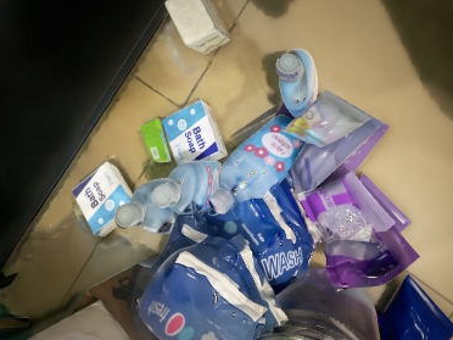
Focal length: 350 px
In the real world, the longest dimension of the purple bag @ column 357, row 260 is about 123 millimetres.
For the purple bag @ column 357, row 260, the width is 65 millimetres.
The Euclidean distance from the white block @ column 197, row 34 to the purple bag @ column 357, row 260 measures 399 millimetres.
